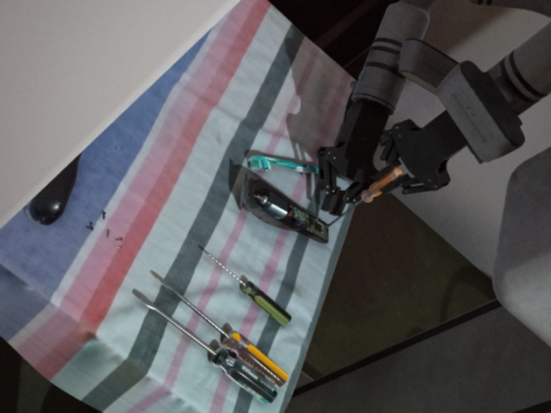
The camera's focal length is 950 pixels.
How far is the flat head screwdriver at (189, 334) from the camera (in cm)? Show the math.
Real size ~ 18.2 cm
Edges: (140, 297), (274, 399)
Apparent size = sqrt((274 - 140)**2 + (399 - 297)**2) = 168 px
Distance from the camera = focal length * real size / apparent size = 950 * 18.2 / 168 = 102.9 cm
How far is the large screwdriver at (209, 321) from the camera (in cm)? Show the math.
Real size ~ 18.0 cm
Edges: (157, 278), (284, 383)
Apparent size = sqrt((284 - 157)**2 + (383 - 278)**2) = 165 px
Distance from the camera = focal length * real size / apparent size = 950 * 18.0 / 165 = 103.6 cm
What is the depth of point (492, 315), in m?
1.22
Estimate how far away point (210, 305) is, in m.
1.03
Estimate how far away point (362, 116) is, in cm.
117.1
